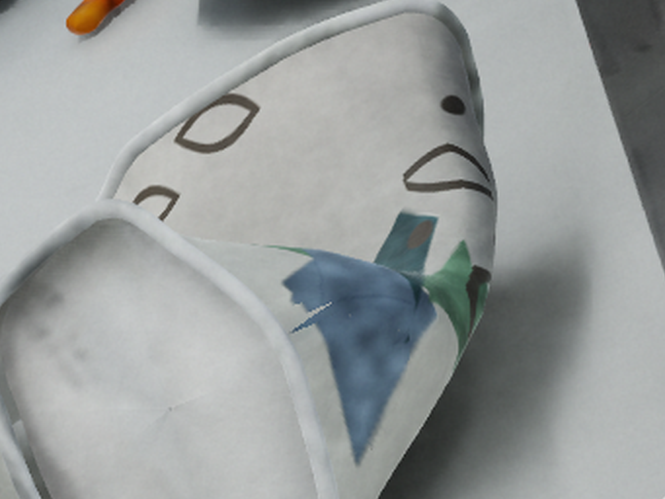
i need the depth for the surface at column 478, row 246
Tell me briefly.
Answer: 563 millimeters from the camera.
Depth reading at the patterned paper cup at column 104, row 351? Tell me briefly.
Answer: Somewhere near 536 millimeters.
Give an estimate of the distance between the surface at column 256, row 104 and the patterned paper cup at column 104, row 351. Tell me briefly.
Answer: ~81 millimeters
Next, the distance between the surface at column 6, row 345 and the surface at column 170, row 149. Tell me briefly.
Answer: I get 85 millimeters.
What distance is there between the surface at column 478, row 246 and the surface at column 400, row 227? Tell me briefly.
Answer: 14 millimeters or so.
